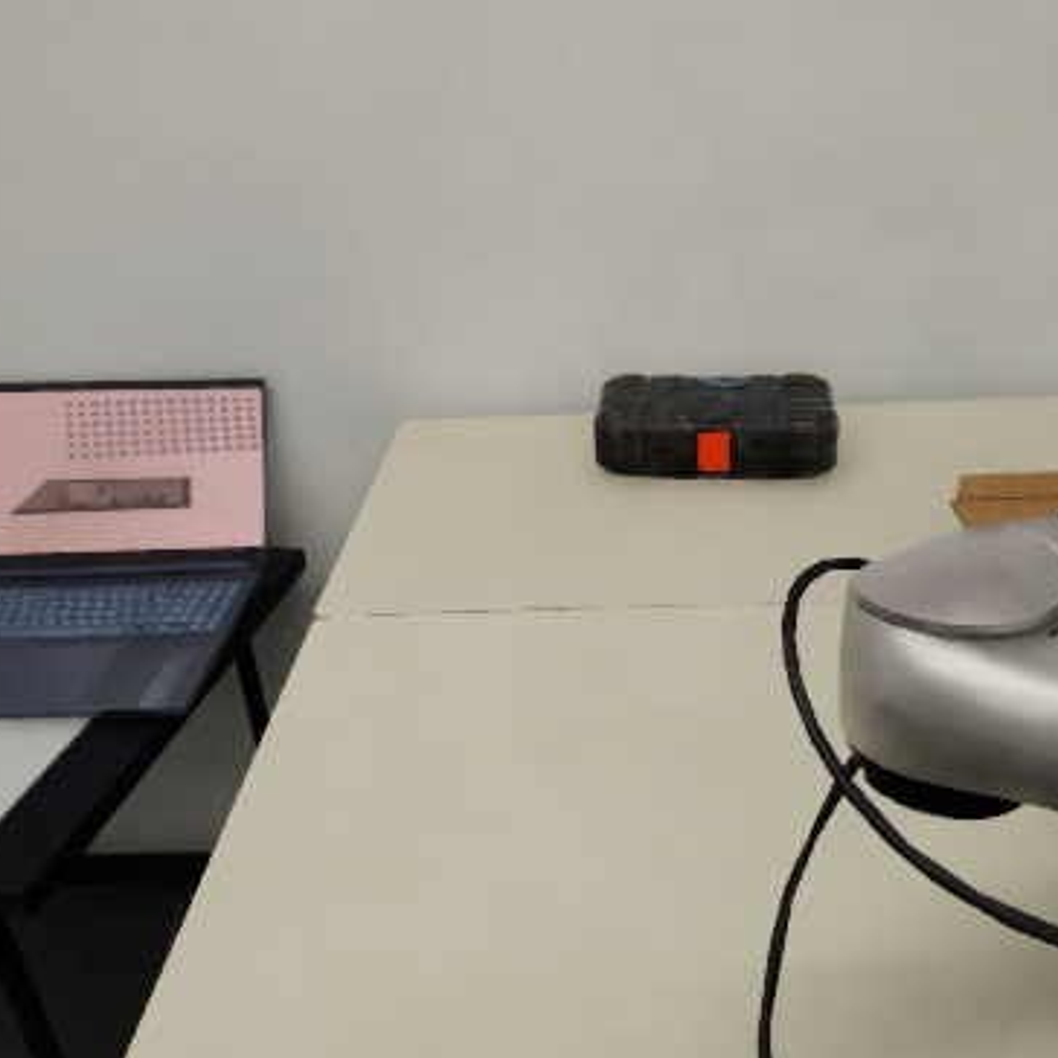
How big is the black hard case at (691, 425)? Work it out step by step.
True size ≈ 24.9 cm
Edges: (593, 425), (840, 425)
Apparent size = 840 - 593 = 247 px
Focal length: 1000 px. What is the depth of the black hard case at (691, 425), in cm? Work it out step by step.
Distance = focal length × true size / apparent size = 1000 × 24.9 / 247 = 100.8 cm
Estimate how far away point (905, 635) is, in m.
0.301
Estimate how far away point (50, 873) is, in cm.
85.9
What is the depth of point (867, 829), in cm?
62.0
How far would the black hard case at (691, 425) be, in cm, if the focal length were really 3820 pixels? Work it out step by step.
Distance = focal length × true size / apparent size = 3820 × 24.9 / 247 = 385.1 cm
